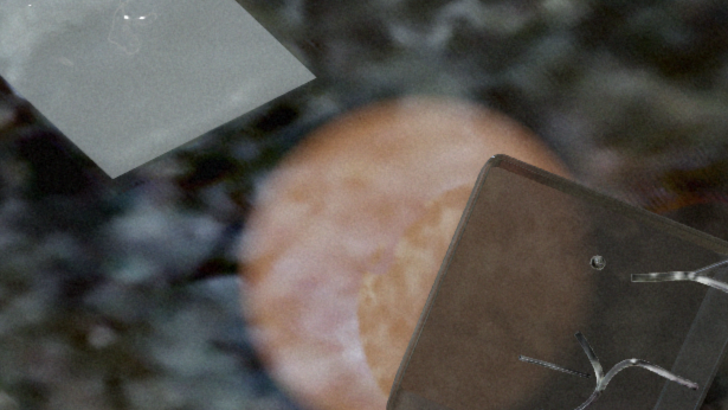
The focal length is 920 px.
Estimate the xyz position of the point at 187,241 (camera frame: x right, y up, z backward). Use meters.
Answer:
(-0.038, -0.008, -0.196)

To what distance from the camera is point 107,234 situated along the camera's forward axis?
19.5cm

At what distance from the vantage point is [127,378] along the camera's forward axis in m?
0.201

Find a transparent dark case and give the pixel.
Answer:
(571,348)

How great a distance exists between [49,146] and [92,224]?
0.019 metres

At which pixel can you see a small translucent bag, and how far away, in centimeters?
(85,25), 18.3 centimeters

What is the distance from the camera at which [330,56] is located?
19.1 cm

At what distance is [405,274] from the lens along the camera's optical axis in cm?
20.0

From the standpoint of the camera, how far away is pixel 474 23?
19.2 centimetres

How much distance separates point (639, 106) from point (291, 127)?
7.4cm

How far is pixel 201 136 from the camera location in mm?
193

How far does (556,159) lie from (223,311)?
7.9cm

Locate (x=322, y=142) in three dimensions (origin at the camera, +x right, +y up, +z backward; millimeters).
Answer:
(-9, 13, -194)

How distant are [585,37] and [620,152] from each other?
0.085 ft

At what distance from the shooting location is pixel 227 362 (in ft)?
0.661

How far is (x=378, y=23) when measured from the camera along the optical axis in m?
0.191
